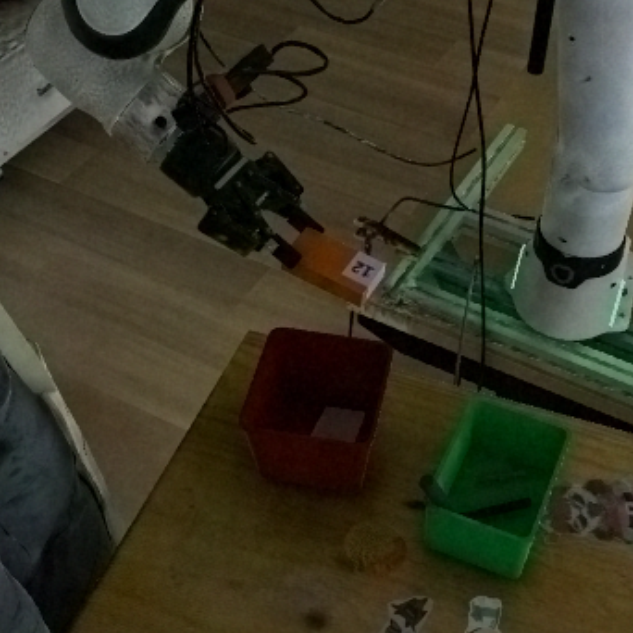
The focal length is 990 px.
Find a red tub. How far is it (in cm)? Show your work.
Location: (311, 369)
Opposite edges: (294, 482), (328, 333)
Size in pixels = sqrt((328 - 294)**2 + (482 - 333)**2) = 153 px
Real size ~ 15.4 cm
Distance = focal length * real size / size in pixels = 990 * 15.4 / 153 = 99.6 cm
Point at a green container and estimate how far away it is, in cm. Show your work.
Location: (493, 437)
Opposite edges: (463, 560), (519, 411)
Size in pixels = sqrt((519 - 463)**2 + (560 - 411)**2) = 159 px
Real size ~ 15.5 cm
Distance = focal length * real size / size in pixels = 990 * 15.5 / 159 = 96.5 cm
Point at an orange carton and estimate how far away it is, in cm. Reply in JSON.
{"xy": [354, 282], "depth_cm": 101.5}
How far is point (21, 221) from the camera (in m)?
2.69
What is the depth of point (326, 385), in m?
1.06
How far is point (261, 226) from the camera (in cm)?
100.4
